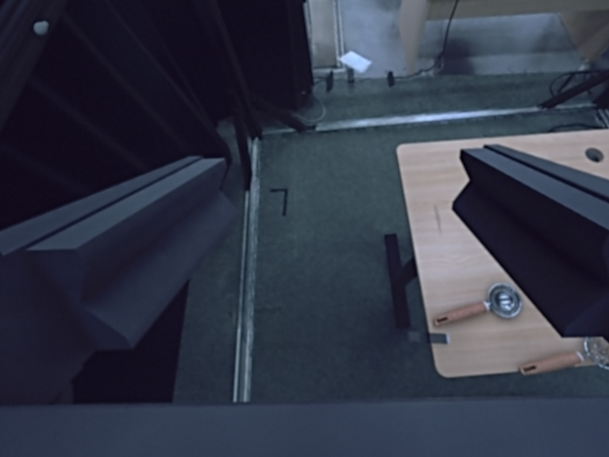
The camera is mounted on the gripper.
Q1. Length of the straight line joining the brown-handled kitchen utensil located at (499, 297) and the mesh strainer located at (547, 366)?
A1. ~151 mm

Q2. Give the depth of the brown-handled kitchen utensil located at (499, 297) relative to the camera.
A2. ~562 mm

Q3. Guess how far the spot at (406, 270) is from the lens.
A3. ~912 mm

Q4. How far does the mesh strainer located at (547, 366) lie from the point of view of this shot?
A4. ~485 mm

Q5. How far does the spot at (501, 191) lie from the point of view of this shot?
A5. ~60 mm

